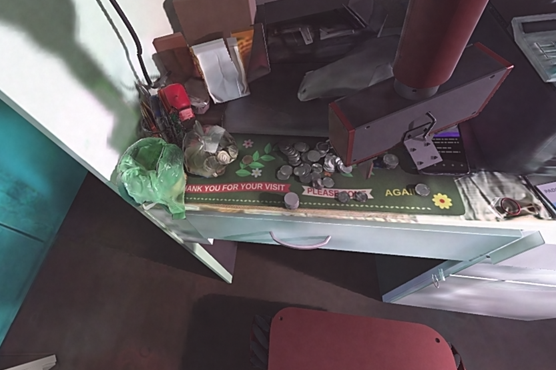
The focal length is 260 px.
Along the viewing direction, how far away is the white paper packet seen at (222,84)? Roughly is fine.
60 cm
What's the green plastic bag seen at (163,177)'s width? Roughly is fine.
12 cm
How wide is the white paper packet seen at (222,84), so I know how far to open the claw? Roughly is fine.
9 cm
